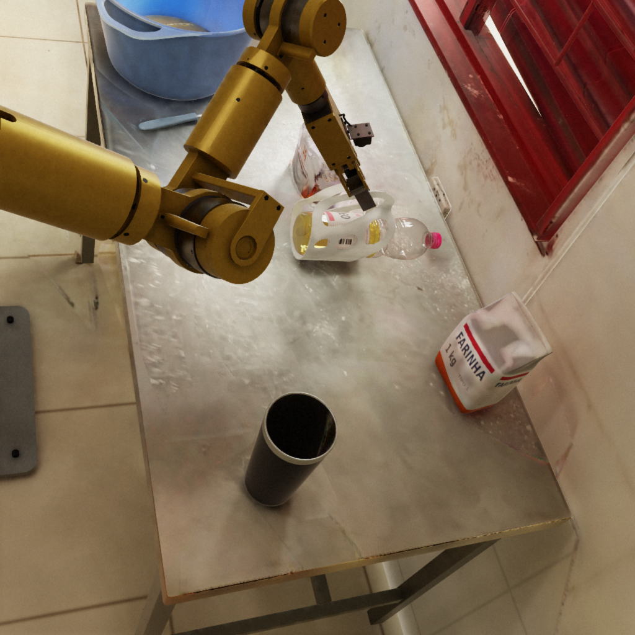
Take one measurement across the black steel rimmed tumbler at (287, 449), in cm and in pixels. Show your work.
True size: about 8.4 cm
Edges: (256, 439), (321, 461)
Size in the image = sqrt((321 - 256)^2 + (461 - 439)^2) = 69 px
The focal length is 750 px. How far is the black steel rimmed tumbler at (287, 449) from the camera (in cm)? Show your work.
Distance from the camera = focal length * true size / size in the image = 750 * 8.4 / 69 = 91.3 cm
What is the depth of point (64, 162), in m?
0.622
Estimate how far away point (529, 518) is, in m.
1.079
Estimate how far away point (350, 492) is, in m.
1.025
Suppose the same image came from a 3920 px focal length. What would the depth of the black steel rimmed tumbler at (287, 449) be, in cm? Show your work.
Distance from the camera = focal length * true size / size in the image = 3920 * 8.4 / 69 = 477.2 cm
